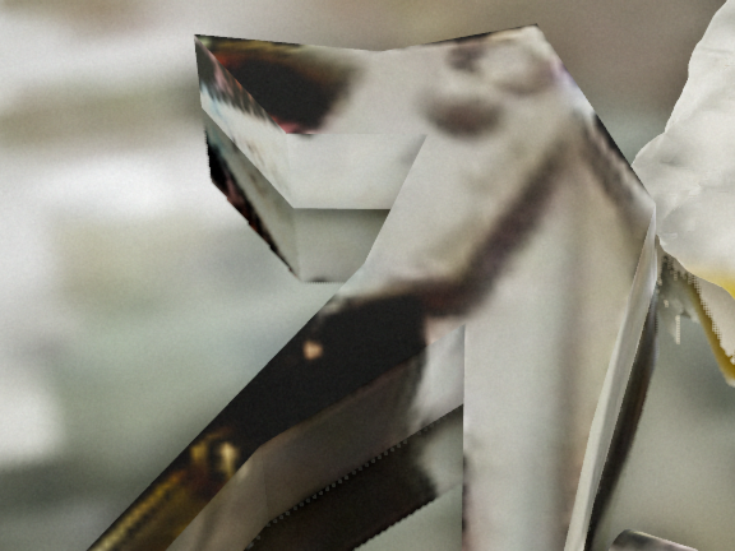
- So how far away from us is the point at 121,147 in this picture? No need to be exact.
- approx. 70 cm
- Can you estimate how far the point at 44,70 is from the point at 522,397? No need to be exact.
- approx. 15 cm
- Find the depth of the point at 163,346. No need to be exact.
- approx. 65 cm
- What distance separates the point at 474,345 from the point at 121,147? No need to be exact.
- approx. 10 cm
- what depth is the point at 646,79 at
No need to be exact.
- approx. 70 cm
